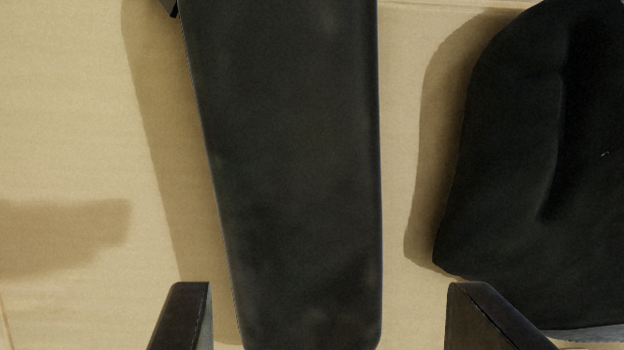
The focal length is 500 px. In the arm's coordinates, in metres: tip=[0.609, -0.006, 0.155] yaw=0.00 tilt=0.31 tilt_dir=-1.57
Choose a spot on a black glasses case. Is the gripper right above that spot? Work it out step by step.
Black glasses case: pixel (306, 134)
Going straight down, the gripper lands at: (301, 153)
Offset right in the picture ≈ 0.001 m
Offset up in the picture ≈ 0.007 m
Picture right, in the arm's axes = (cos(yaw), sin(yaw)) = (cos(0.00), sin(0.00)) = (1.000, 0.000)
Picture up, in the arm's axes = (-sin(yaw), cos(yaw)) = (0.000, 1.000)
Move = offset right × picture right + offset up × picture up = 0.001 × (1.000, 0.000) + 0.007 × (0.000, 1.000) = (0.001, 0.007) m
Target = tip + move = (0.609, -0.006) + (0.001, 0.007) = (0.610, 0.001) m
Distance to move = √(0.001² + 0.007²) = 0.007 m
Lined up (within 0.02 m)? 0.007 < 0.02, so yes
